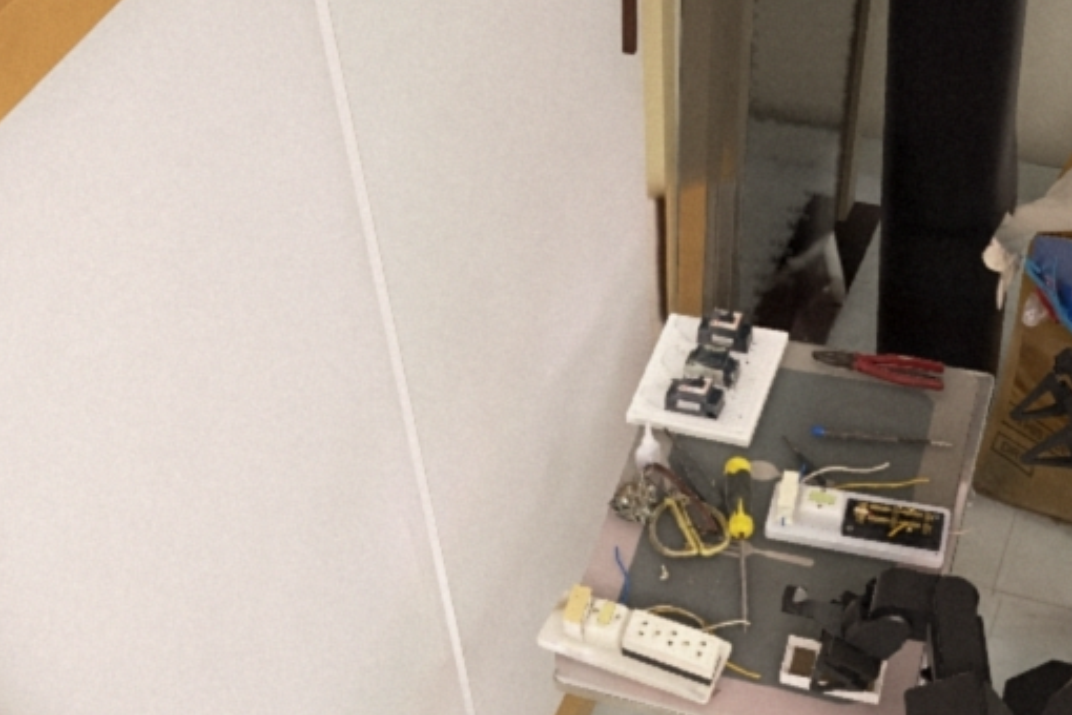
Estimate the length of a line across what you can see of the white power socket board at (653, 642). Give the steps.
Physical span ≈ 8.4 cm
Edge pixels: (640, 681), (662, 618)
Span in the image = √((662 − 640)² + (681 − 618)²) = 67 px
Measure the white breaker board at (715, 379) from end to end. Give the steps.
Physical span ≈ 18.7 cm
Edge pixels: (651, 356), (766, 398)
Span in the image = √((766 − 651)² + (398 − 356)²) = 122 px
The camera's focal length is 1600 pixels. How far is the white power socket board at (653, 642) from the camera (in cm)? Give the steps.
Distance from the camera = focal length × physical span / span in the image = 1600 × 8.4 / 67 = 200.6 cm
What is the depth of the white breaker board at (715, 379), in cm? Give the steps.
Distance from the camera = focal length × physical span / span in the image = 1600 × 18.7 / 122 = 245.2 cm
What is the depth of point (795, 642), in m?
2.01
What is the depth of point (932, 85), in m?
2.61
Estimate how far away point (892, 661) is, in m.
2.02
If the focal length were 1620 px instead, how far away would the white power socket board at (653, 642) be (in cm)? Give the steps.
Distance from the camera = focal length × physical span / span in the image = 1620 × 8.4 / 67 = 203.1 cm
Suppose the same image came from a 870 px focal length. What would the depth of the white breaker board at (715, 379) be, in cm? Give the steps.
Distance from the camera = focal length × physical span / span in the image = 870 × 18.7 / 122 = 133.4 cm
